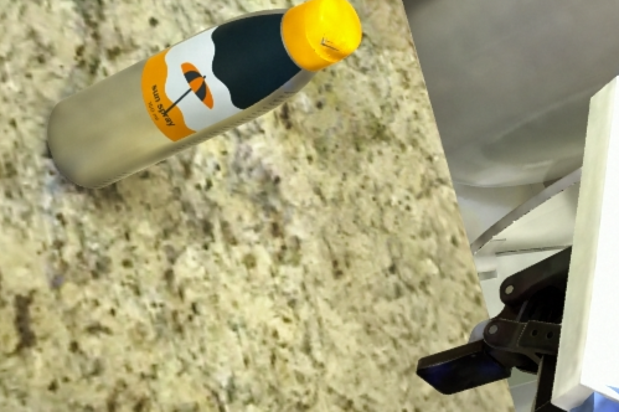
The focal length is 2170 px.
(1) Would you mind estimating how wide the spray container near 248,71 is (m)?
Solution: Around 0.052 m
